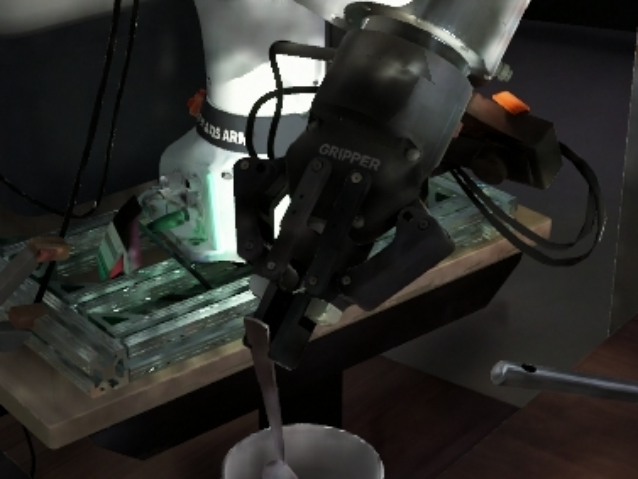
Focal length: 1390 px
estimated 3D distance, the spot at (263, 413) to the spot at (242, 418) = 1.18 meters
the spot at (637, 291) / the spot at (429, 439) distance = 0.50 meters
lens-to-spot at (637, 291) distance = 2.19 meters
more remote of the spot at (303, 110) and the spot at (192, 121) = The spot at (192, 121)
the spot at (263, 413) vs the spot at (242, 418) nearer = The spot at (263, 413)
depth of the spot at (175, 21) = 1.40 meters
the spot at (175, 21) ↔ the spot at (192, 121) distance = 0.12 meters
